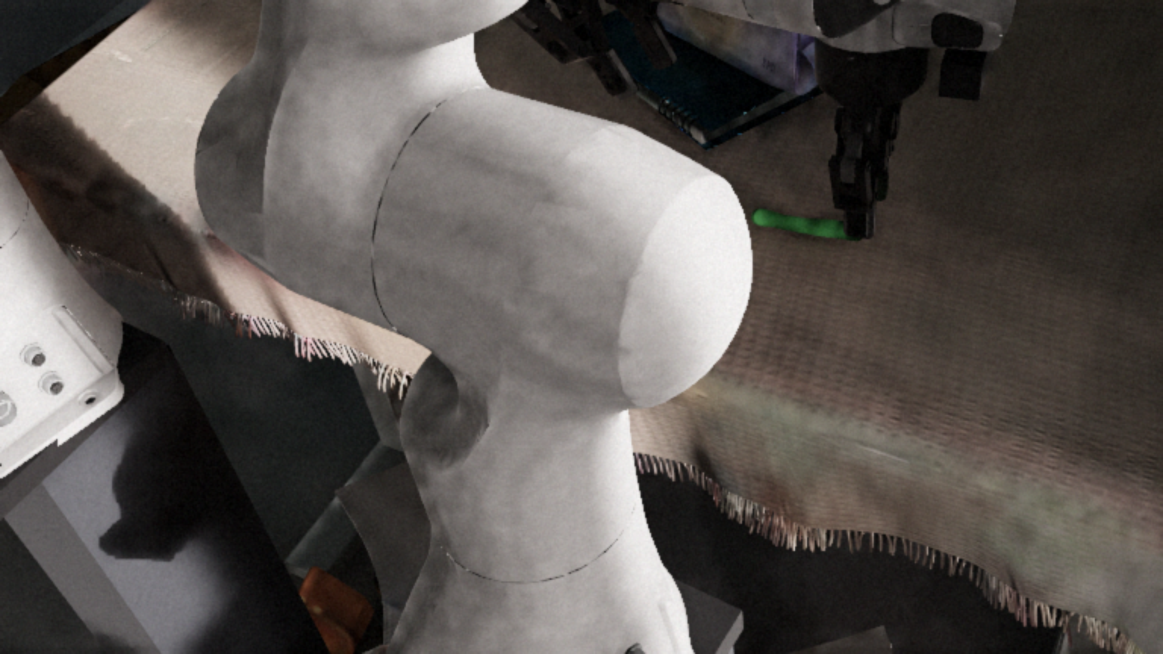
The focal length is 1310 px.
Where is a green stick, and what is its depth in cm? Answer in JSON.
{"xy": [820, 229], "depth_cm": 100.6}
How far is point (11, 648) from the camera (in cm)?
175.6
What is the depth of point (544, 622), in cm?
66.2
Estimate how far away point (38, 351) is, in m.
0.919
